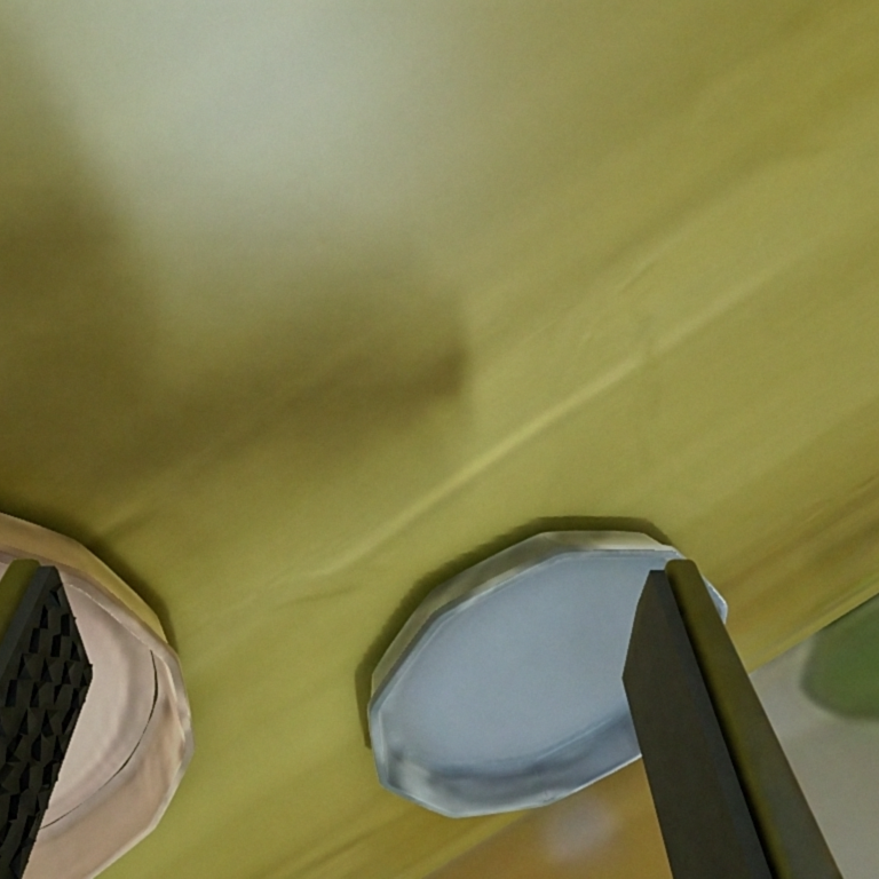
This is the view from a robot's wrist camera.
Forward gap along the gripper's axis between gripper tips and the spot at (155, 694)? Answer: 4.8 centimetres
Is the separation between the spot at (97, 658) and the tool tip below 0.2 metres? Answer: yes
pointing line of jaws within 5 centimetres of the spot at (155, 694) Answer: no
